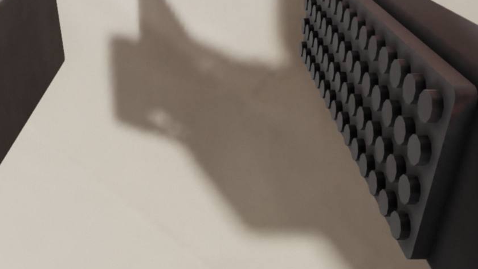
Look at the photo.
In the end effector's own frame, reaching the surface at (144, 137) takes a move of 1.6 cm to the left, 7.0 cm down and 6.8 cm forward.
